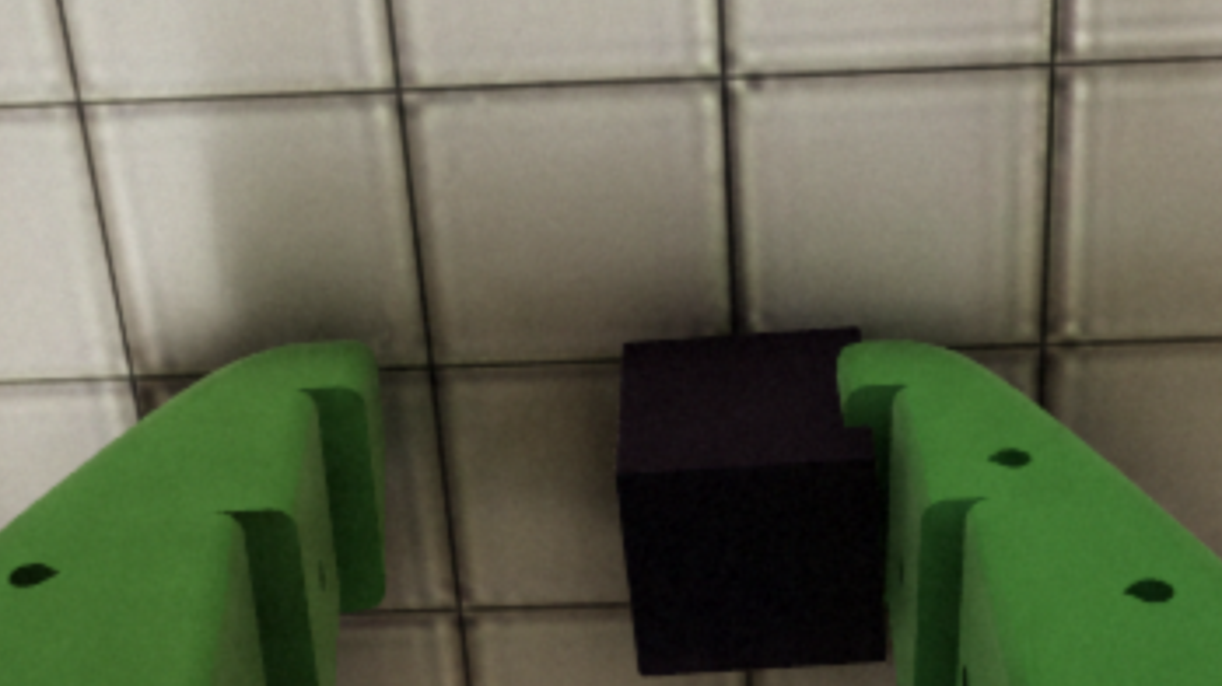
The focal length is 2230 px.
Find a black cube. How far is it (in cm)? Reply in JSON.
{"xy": [712, 488], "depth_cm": 9.1}
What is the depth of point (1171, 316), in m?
0.10
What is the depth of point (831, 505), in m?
0.09
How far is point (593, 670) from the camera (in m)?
0.11
